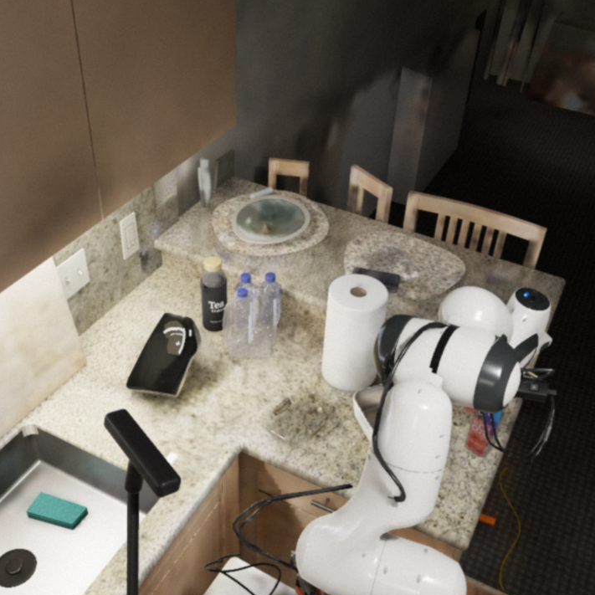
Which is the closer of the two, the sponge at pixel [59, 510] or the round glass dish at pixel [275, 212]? the sponge
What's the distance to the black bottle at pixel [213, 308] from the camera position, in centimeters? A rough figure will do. 203 cm
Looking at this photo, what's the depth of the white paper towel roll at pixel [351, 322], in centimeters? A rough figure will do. 178 cm
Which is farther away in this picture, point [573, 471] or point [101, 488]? point [573, 471]
